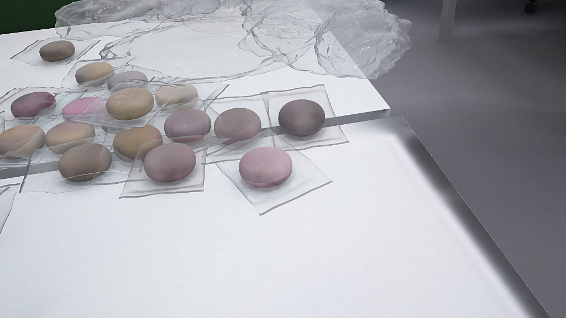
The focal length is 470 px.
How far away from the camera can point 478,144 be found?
1.661 meters

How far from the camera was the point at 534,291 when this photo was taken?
1.145 meters

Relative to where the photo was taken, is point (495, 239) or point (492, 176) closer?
point (495, 239)

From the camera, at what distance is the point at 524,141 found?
1.655 m

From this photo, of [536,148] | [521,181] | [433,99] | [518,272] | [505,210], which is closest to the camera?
[518,272]

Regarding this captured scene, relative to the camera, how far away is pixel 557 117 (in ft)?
5.785

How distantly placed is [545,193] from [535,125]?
40.7 cm

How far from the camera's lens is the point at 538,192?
143.5 centimetres

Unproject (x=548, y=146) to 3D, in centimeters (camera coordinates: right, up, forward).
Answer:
(92.3, 4.5, 162.4)

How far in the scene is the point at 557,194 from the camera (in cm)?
142.2

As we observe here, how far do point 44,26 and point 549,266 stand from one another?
147.5 centimetres

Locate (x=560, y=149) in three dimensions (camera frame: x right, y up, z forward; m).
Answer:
(0.952, 0.031, 1.601)

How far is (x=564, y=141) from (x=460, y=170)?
422 mm

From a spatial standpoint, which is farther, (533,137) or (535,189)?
(533,137)

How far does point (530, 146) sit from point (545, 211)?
343mm

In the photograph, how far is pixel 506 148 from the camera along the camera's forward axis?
1.628 meters

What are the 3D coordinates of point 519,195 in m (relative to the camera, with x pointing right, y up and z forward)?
(0.725, -0.111, 1.431)

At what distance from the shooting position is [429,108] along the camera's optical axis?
188.6cm

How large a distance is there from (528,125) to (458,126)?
25.0cm

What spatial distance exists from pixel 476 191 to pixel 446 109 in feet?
1.675

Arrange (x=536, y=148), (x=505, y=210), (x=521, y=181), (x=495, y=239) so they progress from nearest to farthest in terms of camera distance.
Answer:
(x=495, y=239) → (x=505, y=210) → (x=521, y=181) → (x=536, y=148)

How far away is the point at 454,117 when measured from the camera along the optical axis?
1819 mm

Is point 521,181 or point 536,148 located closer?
point 521,181
